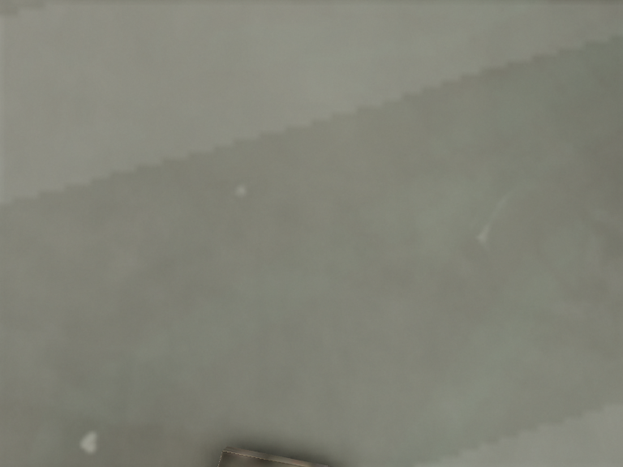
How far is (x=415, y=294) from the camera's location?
0.125 metres

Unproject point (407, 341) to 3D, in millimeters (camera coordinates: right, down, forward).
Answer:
(23, 26, 123)

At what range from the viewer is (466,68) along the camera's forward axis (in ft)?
0.465

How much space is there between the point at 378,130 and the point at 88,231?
0.079m

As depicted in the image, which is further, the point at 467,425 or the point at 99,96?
the point at 99,96

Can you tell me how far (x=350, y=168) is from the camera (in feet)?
0.440

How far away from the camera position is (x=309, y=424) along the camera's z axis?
0.386 feet

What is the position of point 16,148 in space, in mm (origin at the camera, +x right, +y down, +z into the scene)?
(-78, -22, 136)

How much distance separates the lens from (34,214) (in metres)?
0.131

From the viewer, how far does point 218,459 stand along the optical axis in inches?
4.56

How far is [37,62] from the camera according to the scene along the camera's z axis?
14.2 centimetres

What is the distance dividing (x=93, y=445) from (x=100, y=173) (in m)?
0.066

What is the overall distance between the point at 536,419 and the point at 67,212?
12.4 centimetres

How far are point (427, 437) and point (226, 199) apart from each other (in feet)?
0.245

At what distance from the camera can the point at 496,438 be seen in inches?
4.60

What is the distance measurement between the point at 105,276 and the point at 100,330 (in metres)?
0.013

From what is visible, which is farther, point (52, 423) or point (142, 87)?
point (142, 87)

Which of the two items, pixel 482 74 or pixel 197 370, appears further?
pixel 482 74

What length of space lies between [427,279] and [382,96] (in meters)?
0.051

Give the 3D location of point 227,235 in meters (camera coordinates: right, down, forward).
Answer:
(-0.021, 0.001, 0.129)

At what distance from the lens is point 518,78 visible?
141 millimetres
